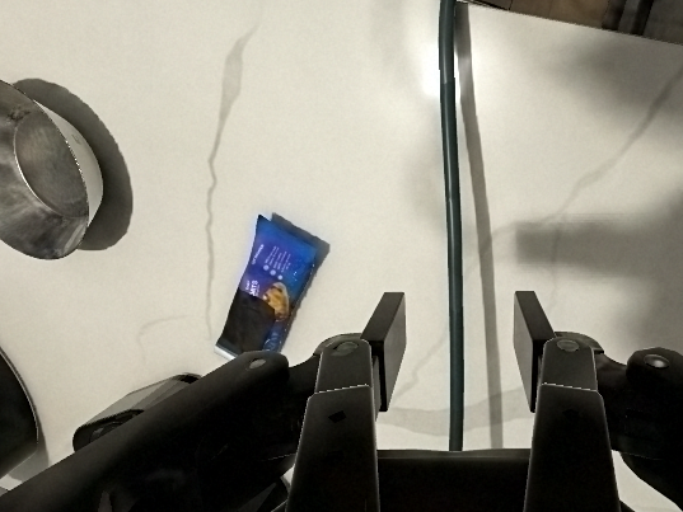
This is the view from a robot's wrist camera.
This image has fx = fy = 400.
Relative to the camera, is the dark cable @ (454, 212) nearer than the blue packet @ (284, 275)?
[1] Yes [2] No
[1] Yes
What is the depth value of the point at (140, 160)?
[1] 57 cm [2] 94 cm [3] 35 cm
[3] 35 cm
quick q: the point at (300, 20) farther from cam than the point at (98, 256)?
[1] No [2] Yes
[1] No
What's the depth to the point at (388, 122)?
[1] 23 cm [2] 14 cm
[1] 23 cm
